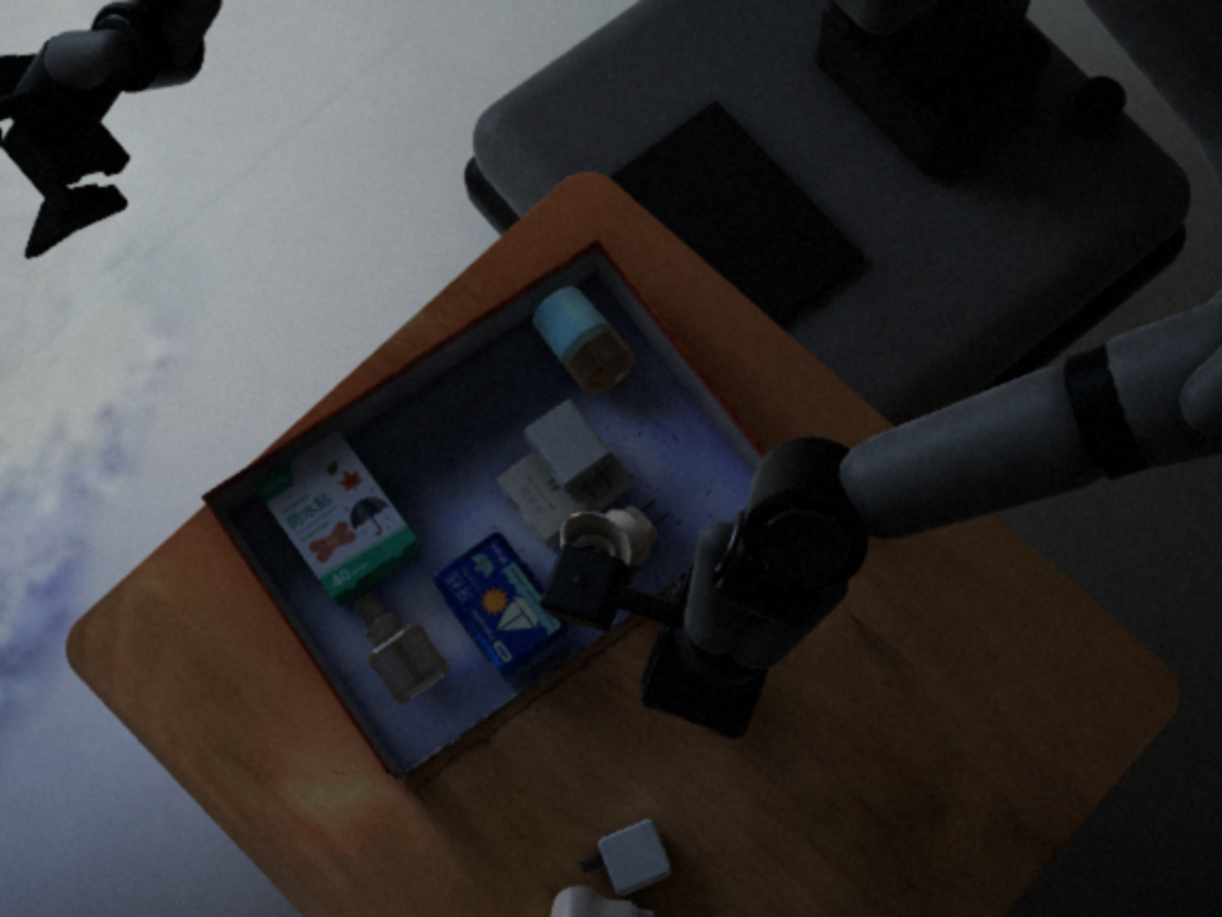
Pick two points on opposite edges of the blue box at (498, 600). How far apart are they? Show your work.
True span ≈ 8.6 cm
Edges: (464, 553), (541, 659)
Span in the image = √((541 - 464)² + (659 - 553)²) = 131 px
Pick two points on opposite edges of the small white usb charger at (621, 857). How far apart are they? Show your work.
True span ≈ 3.7 cm
Edges: (612, 834), (636, 890)
Span in the image = √((636 - 612)² + (890 - 834)²) = 61 px
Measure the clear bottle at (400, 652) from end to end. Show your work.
True span ≈ 5.7 cm
Edges: (376, 617), (426, 689)
Span in the image = √((426 - 376)² + (689 - 617)²) = 88 px
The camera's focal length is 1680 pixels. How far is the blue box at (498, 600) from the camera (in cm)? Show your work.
Distance = focal length · true span / span in the image = 1680 · 8.6 / 131 = 110.3 cm
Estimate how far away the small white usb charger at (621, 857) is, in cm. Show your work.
Distance = focal length · true span / span in the image = 1680 · 3.7 / 61 = 101.9 cm
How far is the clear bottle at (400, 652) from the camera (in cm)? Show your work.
Distance = focal length · true span / span in the image = 1680 · 5.7 / 88 = 108.8 cm
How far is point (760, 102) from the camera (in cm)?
147.4
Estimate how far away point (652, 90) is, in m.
1.477
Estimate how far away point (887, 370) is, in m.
1.394
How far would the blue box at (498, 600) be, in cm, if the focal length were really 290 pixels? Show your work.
Distance = focal length · true span / span in the image = 290 · 8.6 / 131 = 19.0 cm
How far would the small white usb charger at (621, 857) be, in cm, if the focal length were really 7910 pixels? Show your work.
Distance = focal length · true span / span in the image = 7910 · 3.7 / 61 = 479.8 cm
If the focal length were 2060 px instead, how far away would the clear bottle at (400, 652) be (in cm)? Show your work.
Distance = focal length · true span / span in the image = 2060 · 5.7 / 88 = 133.4 cm
